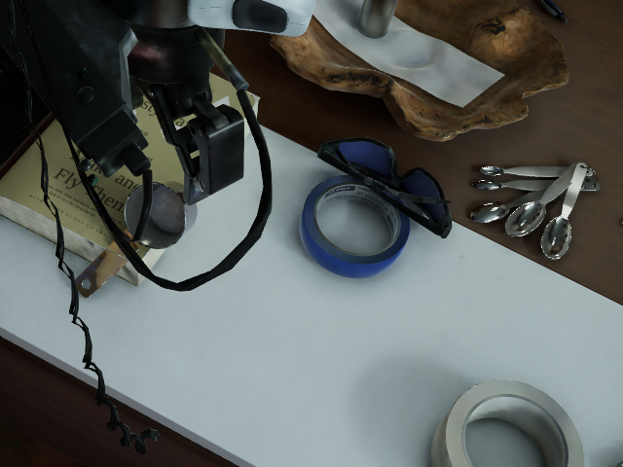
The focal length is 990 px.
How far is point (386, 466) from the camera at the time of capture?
0.758 m

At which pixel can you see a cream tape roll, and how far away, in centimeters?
(500,400), 76.6 centimeters

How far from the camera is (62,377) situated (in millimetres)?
774

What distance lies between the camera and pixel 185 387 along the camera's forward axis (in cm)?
76.6

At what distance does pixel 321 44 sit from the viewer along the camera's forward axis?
3.165 ft

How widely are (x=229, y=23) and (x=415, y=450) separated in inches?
15.18

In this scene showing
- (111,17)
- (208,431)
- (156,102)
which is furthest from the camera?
(208,431)

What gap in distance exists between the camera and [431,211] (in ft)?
2.918

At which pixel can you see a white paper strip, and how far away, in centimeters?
[385,52], 98.6 centimeters

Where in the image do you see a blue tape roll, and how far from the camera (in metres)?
(315, 200), 0.855 metres

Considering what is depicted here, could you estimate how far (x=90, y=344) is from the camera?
0.456m

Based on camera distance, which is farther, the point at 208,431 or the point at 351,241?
the point at 351,241

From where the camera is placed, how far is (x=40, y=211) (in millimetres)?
790

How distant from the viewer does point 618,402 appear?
0.824 metres

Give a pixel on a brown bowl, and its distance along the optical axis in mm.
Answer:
(523, 51), 989 mm

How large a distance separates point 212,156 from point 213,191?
0.109ft

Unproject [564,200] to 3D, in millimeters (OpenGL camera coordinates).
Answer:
(236, 31, -923)

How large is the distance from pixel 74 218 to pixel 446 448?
0.343 m

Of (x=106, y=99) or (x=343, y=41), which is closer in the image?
(x=106, y=99)

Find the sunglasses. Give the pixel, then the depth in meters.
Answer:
(438, 211), 0.879 meters

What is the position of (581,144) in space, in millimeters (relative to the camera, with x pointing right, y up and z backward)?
(268, 88, -978)

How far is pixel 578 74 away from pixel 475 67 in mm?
131
